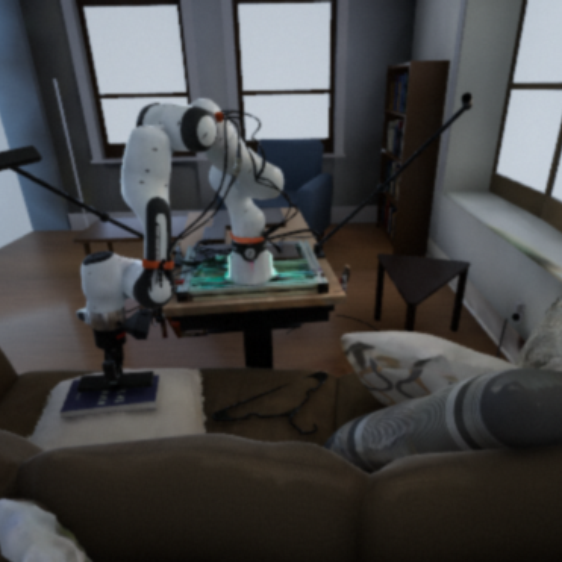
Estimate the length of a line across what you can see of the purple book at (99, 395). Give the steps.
Physical size ≈ 22.7 cm
Opposite edges: (65, 399), (157, 391)
Size in the image = √((157 - 65)² + (399 - 391)²) = 92 px
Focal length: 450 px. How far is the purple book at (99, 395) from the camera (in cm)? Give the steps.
Distance = focal length × physical size / size in the image = 450 × 22.7 / 92 = 111.0 cm
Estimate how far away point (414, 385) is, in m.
1.08
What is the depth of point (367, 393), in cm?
141.4
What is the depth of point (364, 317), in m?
2.89
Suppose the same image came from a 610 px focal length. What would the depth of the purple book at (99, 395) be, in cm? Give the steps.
Distance = focal length × physical size / size in the image = 610 × 22.7 / 92 = 150.5 cm
